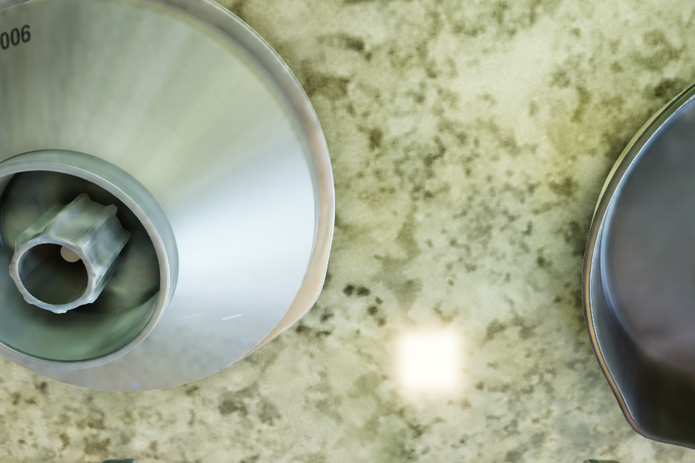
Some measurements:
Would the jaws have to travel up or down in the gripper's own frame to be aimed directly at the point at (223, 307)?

down

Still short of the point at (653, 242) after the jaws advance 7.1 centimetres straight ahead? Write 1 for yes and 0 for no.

1

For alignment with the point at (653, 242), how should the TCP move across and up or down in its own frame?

right 11.0 centimetres, down 2.1 centimetres

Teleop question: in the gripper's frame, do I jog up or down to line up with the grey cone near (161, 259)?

up

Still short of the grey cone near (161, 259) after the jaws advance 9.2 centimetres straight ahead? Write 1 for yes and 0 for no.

0

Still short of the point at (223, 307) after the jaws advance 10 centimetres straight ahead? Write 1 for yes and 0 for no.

0

